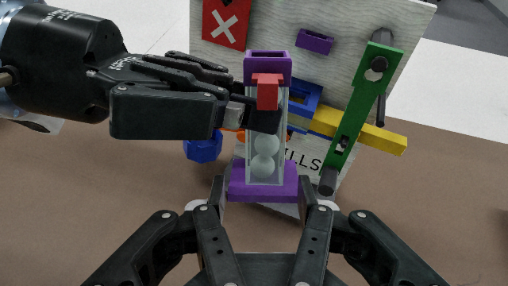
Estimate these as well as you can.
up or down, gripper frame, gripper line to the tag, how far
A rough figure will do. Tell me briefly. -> 9 centimeters up.
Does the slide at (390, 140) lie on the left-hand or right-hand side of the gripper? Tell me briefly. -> My answer: right.
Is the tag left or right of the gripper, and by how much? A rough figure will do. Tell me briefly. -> Estimate: 3 centimeters to the left.
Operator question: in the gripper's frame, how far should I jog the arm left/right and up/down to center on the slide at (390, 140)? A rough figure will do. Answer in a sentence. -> The in-plane displacement from the gripper axis to the slide at (390, 140) amounts to 17 centimeters to the right and 4 centimeters down.
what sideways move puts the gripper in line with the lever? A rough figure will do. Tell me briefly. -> Just about 12 centimeters to the right.
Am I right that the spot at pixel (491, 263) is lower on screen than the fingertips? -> Yes.
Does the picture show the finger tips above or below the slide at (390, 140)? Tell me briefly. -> The finger tips appear below the slide at (390, 140) in the picture.
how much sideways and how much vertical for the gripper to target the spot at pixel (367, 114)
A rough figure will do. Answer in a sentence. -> Shift 13 centimeters to the right and 0 centimeters up.
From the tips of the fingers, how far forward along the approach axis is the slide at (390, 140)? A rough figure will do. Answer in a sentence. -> I'd say 18 centimeters.
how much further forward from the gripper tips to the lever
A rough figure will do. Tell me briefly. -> About 17 centimeters along the axis.
